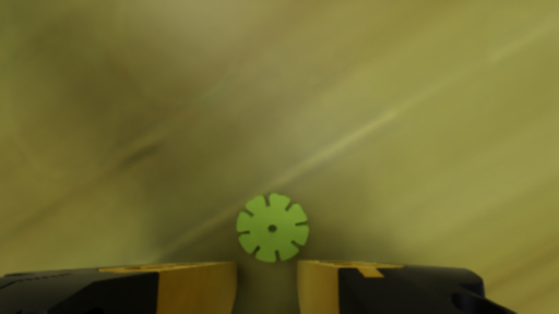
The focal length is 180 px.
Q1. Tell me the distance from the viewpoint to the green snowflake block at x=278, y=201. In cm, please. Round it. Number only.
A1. 8

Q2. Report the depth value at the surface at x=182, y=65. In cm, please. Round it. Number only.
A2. 8

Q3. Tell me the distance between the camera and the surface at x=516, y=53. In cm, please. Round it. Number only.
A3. 8

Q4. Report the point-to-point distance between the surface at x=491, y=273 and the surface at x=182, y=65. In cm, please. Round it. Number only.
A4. 17

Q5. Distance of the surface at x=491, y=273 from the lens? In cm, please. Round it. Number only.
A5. 9

